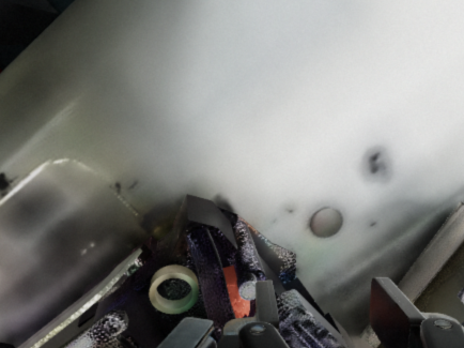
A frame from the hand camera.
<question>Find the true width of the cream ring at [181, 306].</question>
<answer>3.2 cm.</answer>
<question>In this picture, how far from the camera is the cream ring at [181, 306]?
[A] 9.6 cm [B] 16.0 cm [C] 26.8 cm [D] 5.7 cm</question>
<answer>[C]</answer>
